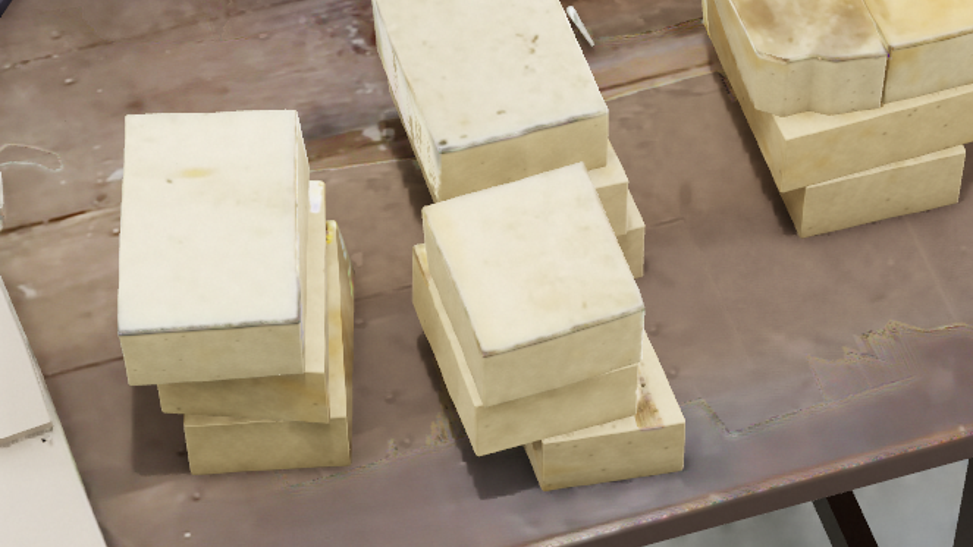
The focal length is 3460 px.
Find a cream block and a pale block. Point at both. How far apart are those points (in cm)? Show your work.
Cream block: pixel (501, 283), depth ≈ 181.4 cm
Pale block: pixel (197, 274), depth ≈ 180.8 cm
Gap across the image ≈ 15.8 cm
Depth gap = 181.4 − 180.8 = 0.6 cm
Total distance = √(gap across the image² + depth gap²) = √(15.8² + 0.6²) = 15.8 cm
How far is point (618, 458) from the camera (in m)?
1.905
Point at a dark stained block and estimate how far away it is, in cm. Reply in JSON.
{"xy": [816, 21], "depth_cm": 192.8}
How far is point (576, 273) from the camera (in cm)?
182.0
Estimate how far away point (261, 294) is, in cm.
180.3
